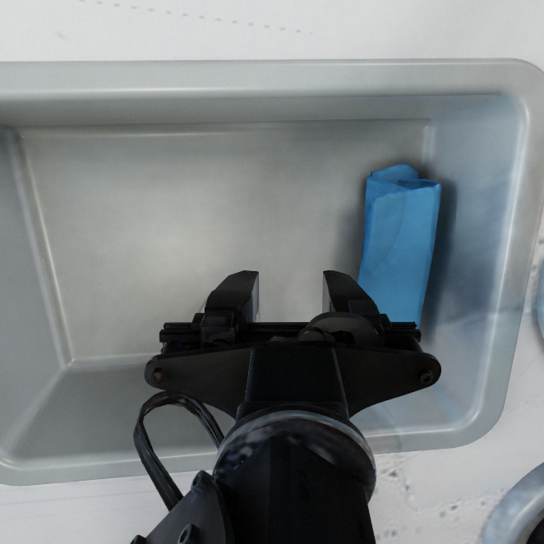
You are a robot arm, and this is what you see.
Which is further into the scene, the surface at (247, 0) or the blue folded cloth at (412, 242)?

the blue folded cloth at (412, 242)

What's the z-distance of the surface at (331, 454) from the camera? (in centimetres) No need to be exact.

10 centimetres

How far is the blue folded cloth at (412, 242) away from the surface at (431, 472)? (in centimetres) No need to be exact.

13 centimetres

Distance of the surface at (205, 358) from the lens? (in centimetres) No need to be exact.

15 centimetres

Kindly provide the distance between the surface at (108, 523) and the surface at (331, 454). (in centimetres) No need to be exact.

18 centimetres

